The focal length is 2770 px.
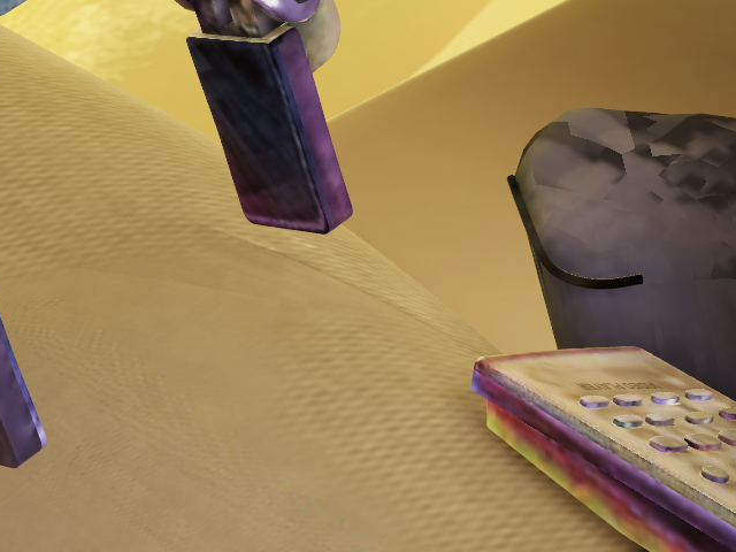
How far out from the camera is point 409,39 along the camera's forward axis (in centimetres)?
190.8

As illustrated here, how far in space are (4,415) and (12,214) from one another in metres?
0.200

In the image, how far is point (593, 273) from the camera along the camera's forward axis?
643 mm

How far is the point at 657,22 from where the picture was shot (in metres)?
1.123

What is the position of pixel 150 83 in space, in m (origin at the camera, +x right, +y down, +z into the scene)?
(-0.148, -0.130, 1.874)

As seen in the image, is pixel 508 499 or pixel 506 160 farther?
pixel 506 160

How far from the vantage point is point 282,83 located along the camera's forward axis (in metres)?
0.465

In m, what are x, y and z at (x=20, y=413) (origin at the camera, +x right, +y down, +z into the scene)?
(-0.054, 0.021, 0.433)

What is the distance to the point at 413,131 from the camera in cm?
106.7

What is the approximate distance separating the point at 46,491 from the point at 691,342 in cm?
17.1

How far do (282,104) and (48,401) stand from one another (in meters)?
0.124

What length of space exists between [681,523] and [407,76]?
1345 millimetres

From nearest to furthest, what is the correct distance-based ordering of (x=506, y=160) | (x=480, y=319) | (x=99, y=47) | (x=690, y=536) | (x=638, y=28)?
(x=690, y=536) → (x=480, y=319) → (x=506, y=160) → (x=638, y=28) → (x=99, y=47)

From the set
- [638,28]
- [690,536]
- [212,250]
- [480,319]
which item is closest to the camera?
[690,536]

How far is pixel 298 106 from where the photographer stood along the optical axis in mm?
468

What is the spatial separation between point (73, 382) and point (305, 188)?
0.114 meters

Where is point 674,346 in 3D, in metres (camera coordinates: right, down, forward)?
(0.071, 0.016, 0.644)

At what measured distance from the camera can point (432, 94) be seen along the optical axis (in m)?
1.088

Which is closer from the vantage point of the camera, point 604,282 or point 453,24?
point 604,282

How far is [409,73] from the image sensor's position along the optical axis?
187.7 centimetres

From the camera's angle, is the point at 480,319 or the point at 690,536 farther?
the point at 480,319

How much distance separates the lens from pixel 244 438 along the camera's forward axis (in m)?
0.560

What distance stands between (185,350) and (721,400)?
114mm
